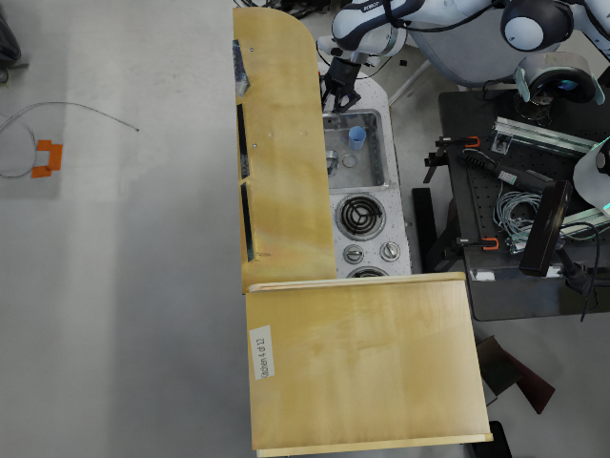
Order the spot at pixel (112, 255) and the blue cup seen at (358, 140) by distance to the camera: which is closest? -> The blue cup seen at (358, 140).
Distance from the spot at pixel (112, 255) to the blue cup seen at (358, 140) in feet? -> Roughly 3.2 ft.
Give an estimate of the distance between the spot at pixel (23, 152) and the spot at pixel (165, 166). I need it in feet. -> Roughly 1.8 ft.
